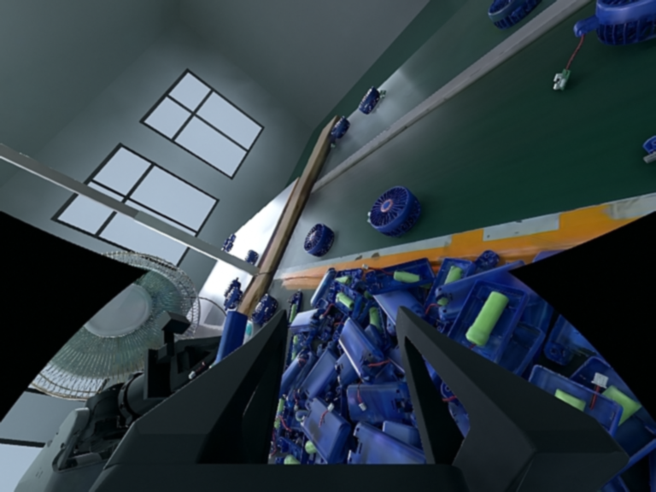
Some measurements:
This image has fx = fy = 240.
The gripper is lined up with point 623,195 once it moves 25.5 cm to the right and 3.3 cm up.
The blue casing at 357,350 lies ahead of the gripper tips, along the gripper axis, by 12.0 cm.
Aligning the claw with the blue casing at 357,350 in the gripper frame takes 3.0 cm to the right and 16.8 cm down.
